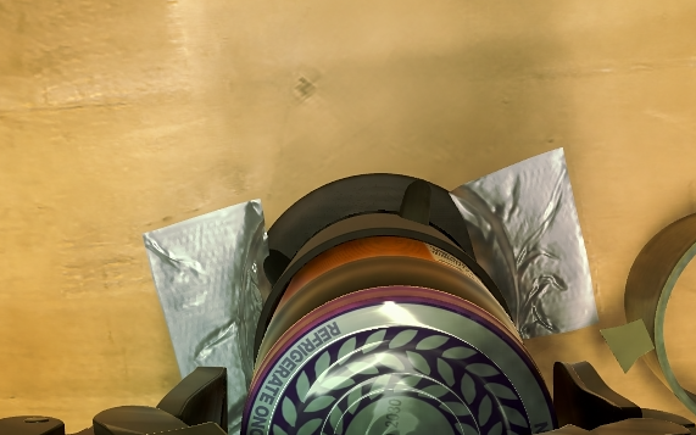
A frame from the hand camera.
Question: Give me the depth of the point at 681,169. Tell me briefly.
Answer: Looks like 0.271 m.

Question: Give me the depth of the tape roll near 640,324. Tell me briefly.
Answer: Looks like 0.252 m.

Question: Give me the depth of the point at 351,22. Tell me briefly.
Answer: Looks like 0.268 m.

Question: Give me the depth of the point at 657,129. Tell me briefly.
Answer: Looks like 0.270 m.

